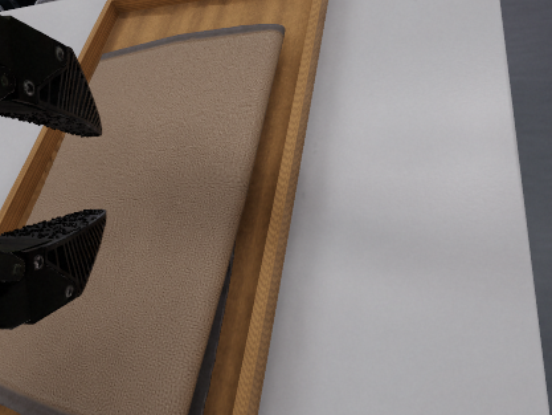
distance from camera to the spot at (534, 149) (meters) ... 1.121
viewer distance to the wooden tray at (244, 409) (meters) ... 0.209
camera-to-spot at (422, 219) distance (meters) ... 0.264
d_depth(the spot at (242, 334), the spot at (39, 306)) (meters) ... 0.123
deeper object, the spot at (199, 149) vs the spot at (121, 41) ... spot at (121, 41)
